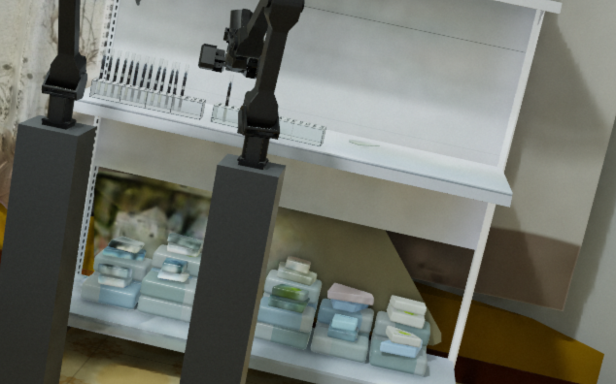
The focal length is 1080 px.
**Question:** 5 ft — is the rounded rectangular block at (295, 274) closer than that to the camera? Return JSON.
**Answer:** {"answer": false}

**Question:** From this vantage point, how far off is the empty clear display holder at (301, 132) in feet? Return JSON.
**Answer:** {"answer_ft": 9.3}

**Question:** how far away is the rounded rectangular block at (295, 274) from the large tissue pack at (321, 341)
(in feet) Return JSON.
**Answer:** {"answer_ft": 0.7}

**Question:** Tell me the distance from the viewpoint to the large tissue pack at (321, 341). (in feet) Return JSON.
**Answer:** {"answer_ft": 10.0}

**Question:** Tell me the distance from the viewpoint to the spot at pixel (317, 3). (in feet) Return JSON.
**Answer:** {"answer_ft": 10.0}

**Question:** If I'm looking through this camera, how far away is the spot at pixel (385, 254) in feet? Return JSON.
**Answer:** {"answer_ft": 10.4}

